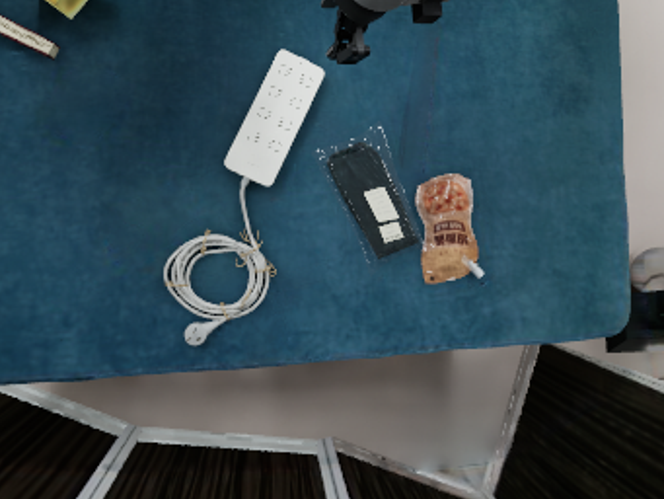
how far is it the coiled power cord at [199, 334] to the orange brown pouch at [450, 248]
Use inches. Tell me briefly. Answer: approx 18.5 inches
Say whether the spot at [637, 468] sits closer to the lens than the white power strip at [256, 149] does. Return a boolean. Answer: False
need distance the spot at [637, 468] to the white power strip at [256, 149]
Use inches. Tell me briefly. Answer: I get 42.3 inches.
If you measured straight from the spot at [252, 207] to the spot at [353, 86] with a ruler, what would you get (inches)? Tell me briefly. Answer: Best guess: 11.4 inches.
Distance between the spot at [37, 227] and the spot at [538, 51] please
Use inches. Tell me briefly. Answer: Looks like 38.2 inches.
What's the distance to the orange brown pouch at [450, 248] from the camera position (inches)? Tell me briefly. Answer: I'd estimate 37.2 inches.
